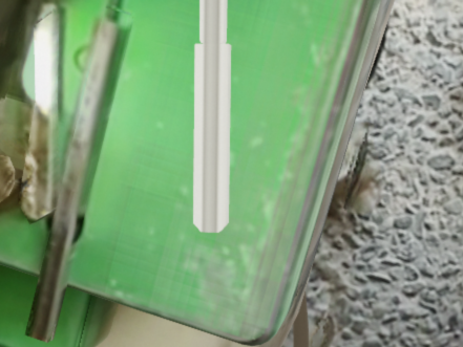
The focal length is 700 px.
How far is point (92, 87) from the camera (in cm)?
15.8
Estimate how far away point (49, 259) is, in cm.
16.3
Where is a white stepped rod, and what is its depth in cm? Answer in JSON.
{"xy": [210, 90], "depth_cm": 15.4}
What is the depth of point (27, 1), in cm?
16.2
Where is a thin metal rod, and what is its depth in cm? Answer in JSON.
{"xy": [69, 196], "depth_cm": 16.1}
